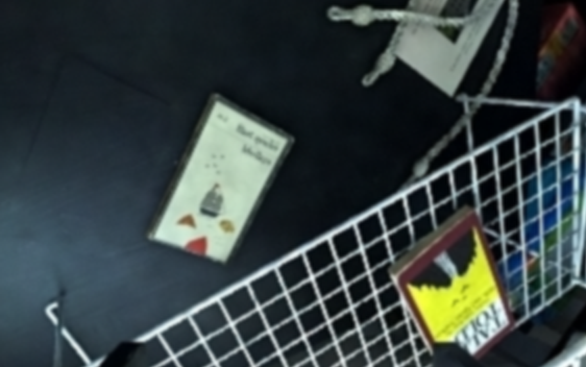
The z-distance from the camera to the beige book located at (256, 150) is 502 mm.
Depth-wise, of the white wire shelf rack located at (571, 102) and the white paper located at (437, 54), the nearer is the white wire shelf rack.
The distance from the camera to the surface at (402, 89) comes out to 591 mm.
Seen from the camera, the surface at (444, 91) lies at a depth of 620 mm.
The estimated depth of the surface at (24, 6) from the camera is 389 mm.
